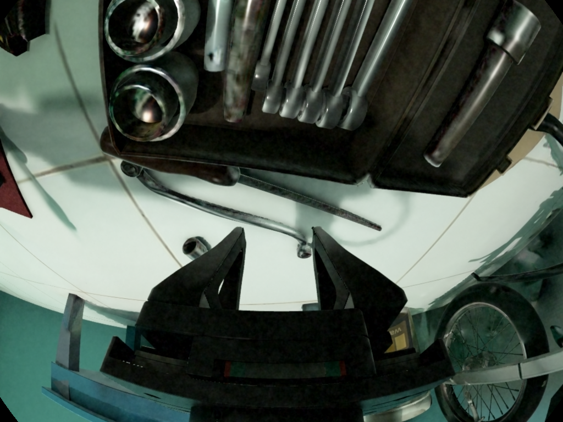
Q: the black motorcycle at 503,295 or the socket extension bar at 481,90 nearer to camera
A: socket extension bar
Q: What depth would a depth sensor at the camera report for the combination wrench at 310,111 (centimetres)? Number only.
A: 13.0
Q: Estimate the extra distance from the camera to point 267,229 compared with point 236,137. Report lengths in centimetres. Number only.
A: 11.8
